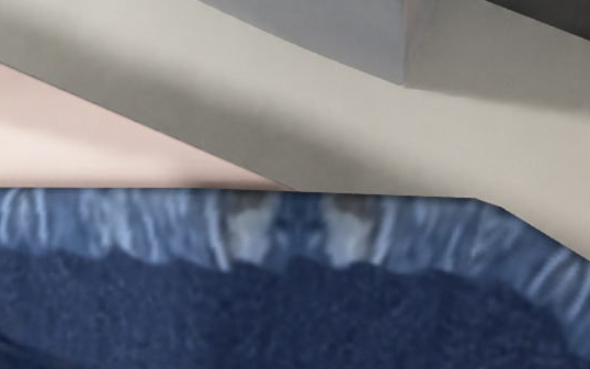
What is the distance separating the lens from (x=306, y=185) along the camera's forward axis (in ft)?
3.18

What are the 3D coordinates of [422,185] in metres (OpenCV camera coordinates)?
(0.119, 0.001, 0.959)

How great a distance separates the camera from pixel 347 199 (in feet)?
0.68

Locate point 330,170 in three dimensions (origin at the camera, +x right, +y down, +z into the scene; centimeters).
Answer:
(3.3, -1.3, 96.8)

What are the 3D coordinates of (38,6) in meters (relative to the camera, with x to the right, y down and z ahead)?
(-0.251, -0.175, 1.002)

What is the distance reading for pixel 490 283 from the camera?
0.20 m

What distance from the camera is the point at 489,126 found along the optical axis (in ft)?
3.13

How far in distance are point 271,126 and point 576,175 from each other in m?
0.28

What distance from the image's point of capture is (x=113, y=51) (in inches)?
39.08

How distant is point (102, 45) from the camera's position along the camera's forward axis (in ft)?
3.26

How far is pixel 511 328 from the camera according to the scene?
7.99 inches

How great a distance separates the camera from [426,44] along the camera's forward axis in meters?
0.96

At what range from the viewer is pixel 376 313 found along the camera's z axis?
20.6 cm

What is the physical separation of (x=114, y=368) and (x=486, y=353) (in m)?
0.08
